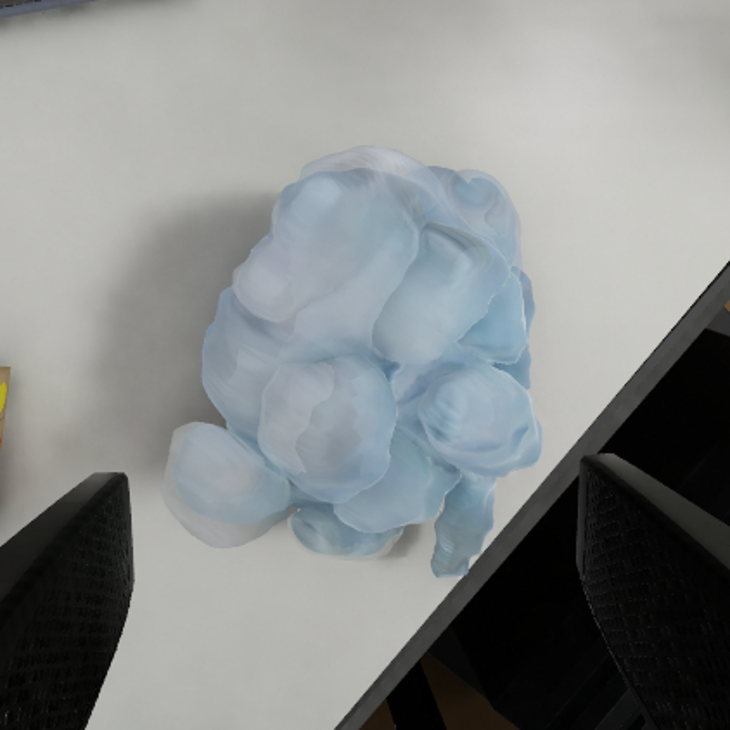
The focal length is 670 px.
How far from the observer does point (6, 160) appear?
0.23m

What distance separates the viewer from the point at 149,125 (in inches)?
9.28

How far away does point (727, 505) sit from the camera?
0.36 metres

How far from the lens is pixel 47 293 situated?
0.25 metres

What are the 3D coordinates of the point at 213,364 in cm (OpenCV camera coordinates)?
(-4.2, -0.4, 18.8)

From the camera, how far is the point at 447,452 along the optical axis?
0.644ft

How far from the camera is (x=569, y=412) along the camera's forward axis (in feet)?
1.02

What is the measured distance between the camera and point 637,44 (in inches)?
10.57

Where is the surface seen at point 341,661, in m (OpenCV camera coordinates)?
(-0.011, 0.117, 0.318)

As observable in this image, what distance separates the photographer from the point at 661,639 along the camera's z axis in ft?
0.34

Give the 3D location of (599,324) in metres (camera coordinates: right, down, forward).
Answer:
(0.102, -0.024, 0.301)

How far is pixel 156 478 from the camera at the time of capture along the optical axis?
277 mm
